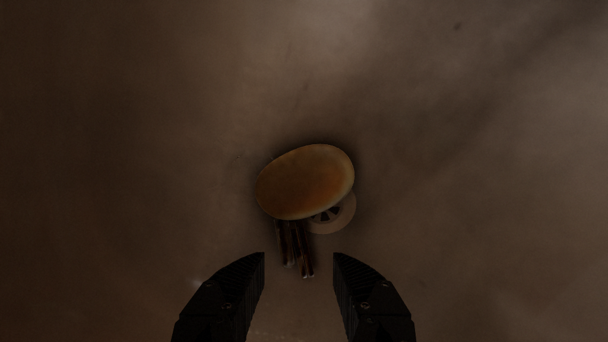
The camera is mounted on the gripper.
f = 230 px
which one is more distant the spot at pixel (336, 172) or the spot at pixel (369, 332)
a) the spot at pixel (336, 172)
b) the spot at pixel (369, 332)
a) the spot at pixel (336, 172)
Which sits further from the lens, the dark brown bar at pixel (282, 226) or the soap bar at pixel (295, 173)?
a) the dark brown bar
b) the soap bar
a) the dark brown bar
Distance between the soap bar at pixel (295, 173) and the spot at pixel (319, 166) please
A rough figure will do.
2 cm
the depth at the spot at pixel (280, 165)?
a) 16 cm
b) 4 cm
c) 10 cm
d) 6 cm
a) 16 cm
